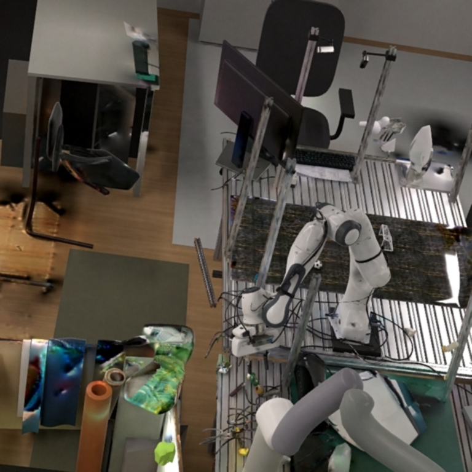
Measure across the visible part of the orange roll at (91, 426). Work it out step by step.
True size: about 10.2 cm
Edge pixels: (81, 425), (106, 428)
Size in the image = sqrt((106 - 81)^2 + (428 - 425)^2) = 25 px
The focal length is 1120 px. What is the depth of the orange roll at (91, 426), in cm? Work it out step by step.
Depth = focal length * true size / size in the image = 1120 * 10.2 / 25 = 457.0 cm
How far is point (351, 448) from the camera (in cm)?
422.2
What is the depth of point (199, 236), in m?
6.19
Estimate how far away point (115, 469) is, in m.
4.78
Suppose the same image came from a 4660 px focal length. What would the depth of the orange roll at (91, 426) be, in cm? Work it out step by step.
Depth = focal length * true size / size in the image = 4660 * 10.2 / 25 = 1901.3 cm
